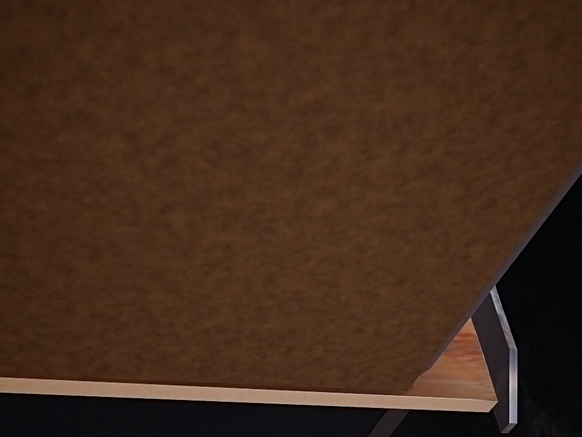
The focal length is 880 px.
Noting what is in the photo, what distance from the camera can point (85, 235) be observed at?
1.065 ft

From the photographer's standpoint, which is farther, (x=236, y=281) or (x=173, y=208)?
(x=236, y=281)

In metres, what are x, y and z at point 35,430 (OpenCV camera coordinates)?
(-0.121, 0.100, 0.421)

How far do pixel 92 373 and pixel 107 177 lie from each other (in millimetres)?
122

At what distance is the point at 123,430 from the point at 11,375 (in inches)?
2.89

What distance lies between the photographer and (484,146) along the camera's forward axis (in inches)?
12.65

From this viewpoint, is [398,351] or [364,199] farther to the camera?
[398,351]

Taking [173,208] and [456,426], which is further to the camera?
[456,426]

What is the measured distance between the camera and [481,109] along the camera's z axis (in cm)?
30.7

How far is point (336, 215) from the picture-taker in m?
0.337

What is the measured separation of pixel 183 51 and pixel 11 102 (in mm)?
56

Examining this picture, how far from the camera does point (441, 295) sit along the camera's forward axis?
388 millimetres

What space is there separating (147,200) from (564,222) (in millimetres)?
491

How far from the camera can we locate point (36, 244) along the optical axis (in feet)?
1.064

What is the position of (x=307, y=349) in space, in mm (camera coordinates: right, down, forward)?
(7, 60, 404)

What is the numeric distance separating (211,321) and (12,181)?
11.3 centimetres

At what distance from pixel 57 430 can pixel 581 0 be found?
11.93 inches

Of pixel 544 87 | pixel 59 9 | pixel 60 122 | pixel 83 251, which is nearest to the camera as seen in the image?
pixel 59 9

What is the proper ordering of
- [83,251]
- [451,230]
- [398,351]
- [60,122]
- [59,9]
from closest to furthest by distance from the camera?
[59,9]
[60,122]
[83,251]
[451,230]
[398,351]

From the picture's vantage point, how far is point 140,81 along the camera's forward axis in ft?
0.905

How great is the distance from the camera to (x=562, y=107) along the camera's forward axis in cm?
31.2

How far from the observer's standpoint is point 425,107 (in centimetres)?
30.2

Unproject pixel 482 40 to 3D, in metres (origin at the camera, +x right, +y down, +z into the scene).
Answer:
(0.062, -0.057, 0.284)
